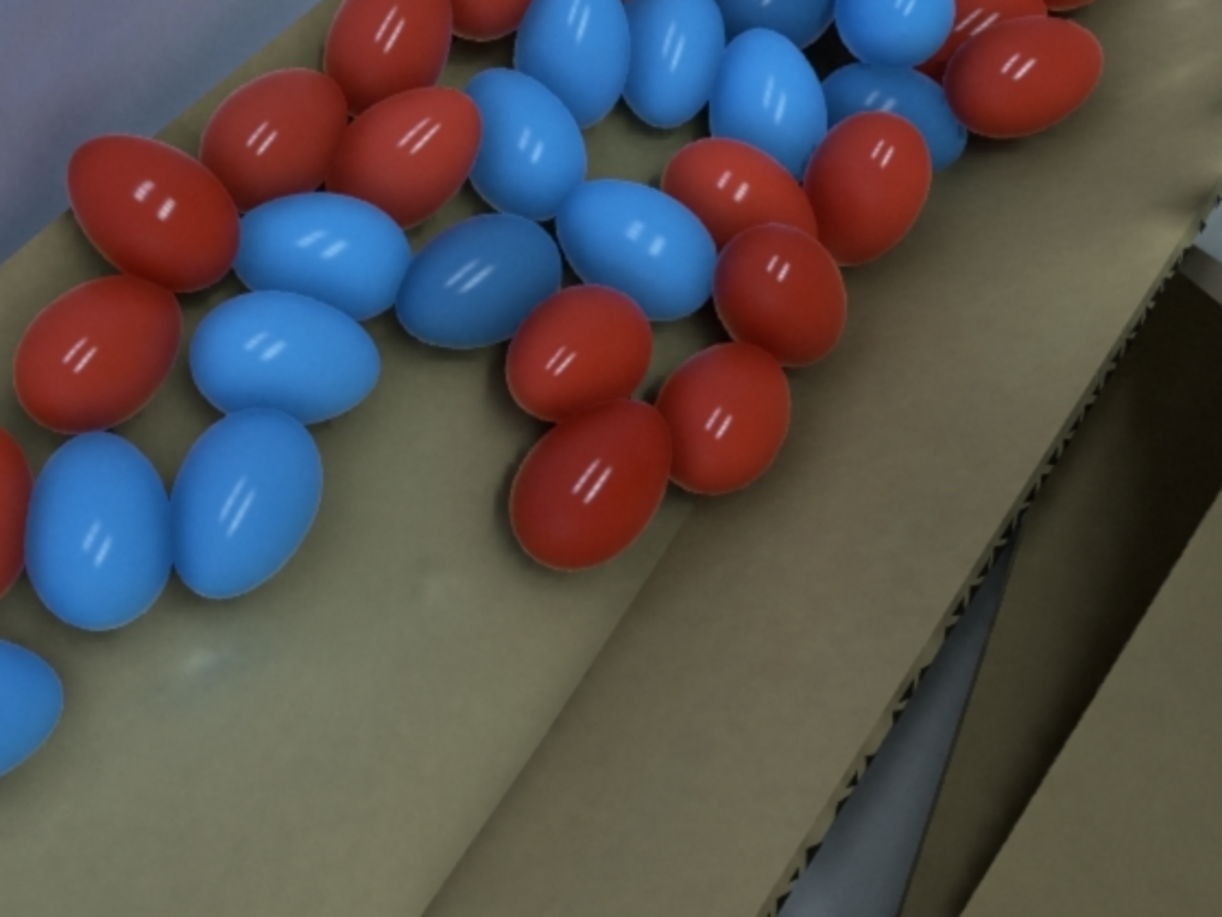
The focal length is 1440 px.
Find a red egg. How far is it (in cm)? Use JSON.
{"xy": [751, 405], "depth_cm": 29.9}
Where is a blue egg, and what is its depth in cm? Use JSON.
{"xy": [280, 341], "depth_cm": 28.8}
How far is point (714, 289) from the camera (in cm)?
32.0
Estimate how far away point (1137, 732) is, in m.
0.253
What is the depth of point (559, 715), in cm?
28.7
